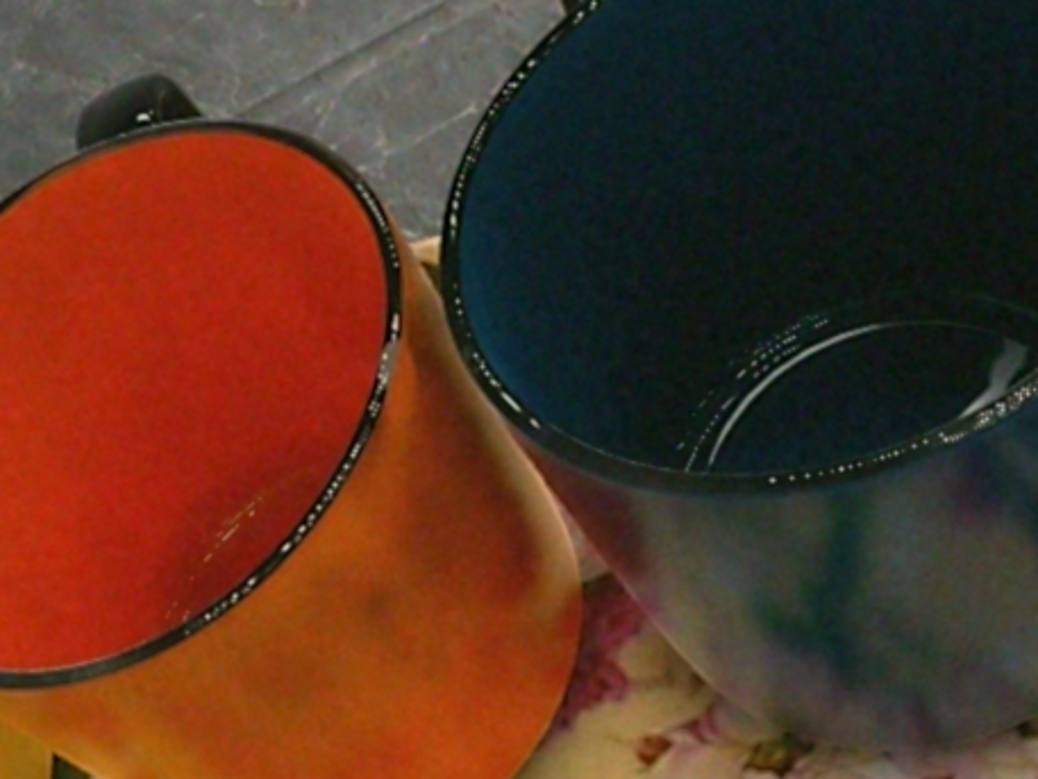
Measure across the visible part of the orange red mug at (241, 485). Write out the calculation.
Physical size ~ 8.1 cm
Edge pixels: (68, 759), (401, 235)
Apparent size = sqrt((401 - 68)**2 + (759 - 235)**2) = 621 px
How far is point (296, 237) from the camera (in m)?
0.26
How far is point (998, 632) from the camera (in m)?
0.21
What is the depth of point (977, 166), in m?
0.25
